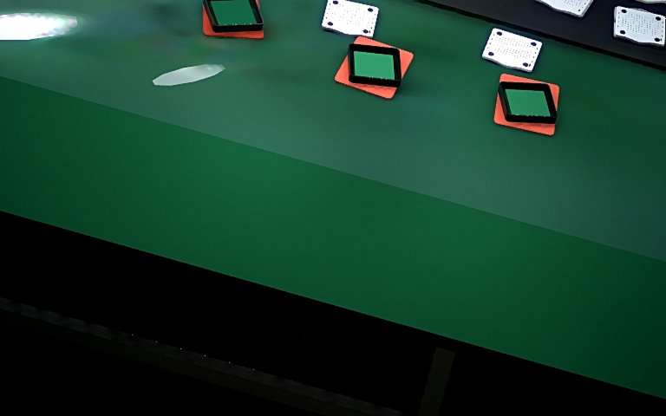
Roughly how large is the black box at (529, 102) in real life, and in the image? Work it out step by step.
Actual span ≈ 11.0 cm
Opposite edges: (500, 101), (554, 104)
Span in the image = sqrt((554 - 500)^2 + (104 - 101)^2) = 54 px
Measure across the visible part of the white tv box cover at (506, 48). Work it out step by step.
Actual span ≈ 10.4 cm
Opposite edges: (487, 43), (536, 58)
Span in the image = sqrt((536 - 487)^2 + (58 - 43)^2) = 51 px
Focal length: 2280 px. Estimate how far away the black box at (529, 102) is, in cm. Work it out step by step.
Depth = focal length * actual span / span in the image = 2280 * 11.0 / 54 = 464.4 cm
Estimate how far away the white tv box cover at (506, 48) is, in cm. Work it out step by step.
Depth = focal length * actual span / span in the image = 2280 * 10.4 / 51 = 464.9 cm
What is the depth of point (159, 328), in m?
4.904
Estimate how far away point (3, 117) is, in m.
4.215
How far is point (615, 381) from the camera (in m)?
3.956
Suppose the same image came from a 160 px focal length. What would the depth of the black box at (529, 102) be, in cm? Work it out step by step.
Depth = focal length * actual span / span in the image = 160 * 11.0 / 54 = 32.6 cm
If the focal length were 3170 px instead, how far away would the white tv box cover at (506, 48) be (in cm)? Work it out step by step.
Depth = focal length * actual span / span in the image = 3170 * 10.4 / 51 = 646.4 cm
